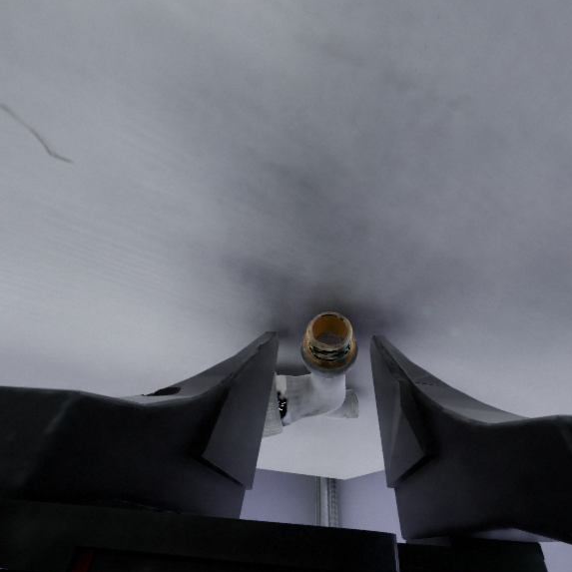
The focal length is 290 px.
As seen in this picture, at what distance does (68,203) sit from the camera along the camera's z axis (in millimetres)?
107

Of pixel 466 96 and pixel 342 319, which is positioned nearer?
pixel 466 96

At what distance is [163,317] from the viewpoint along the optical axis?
0.153 metres

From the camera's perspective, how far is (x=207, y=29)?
0.070m

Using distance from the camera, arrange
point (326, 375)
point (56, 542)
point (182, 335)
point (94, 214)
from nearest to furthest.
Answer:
point (56, 542) < point (94, 214) < point (326, 375) < point (182, 335)

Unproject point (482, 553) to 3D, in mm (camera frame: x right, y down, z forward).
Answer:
(42, 57, 56)

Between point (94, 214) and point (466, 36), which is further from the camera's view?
point (94, 214)

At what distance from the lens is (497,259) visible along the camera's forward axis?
0.110m

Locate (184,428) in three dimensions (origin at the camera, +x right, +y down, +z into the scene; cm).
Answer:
(-2.2, 3.1, 6.5)

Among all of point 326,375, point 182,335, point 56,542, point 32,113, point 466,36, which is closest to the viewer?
point 56,542

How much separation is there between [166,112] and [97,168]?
0.101 feet

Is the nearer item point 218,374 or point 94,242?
point 218,374

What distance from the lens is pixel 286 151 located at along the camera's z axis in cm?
8.8

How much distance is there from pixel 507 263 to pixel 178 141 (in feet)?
0.415

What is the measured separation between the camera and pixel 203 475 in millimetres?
75

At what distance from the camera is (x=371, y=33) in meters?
0.067

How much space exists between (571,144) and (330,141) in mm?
69

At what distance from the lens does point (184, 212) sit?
0.106m

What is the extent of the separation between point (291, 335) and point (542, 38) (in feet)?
0.451

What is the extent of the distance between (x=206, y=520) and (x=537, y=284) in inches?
5.91

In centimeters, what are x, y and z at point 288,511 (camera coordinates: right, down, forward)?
(0.8, 35.1, 44.0)

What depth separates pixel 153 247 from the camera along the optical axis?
119 mm

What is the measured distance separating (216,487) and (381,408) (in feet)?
0.221
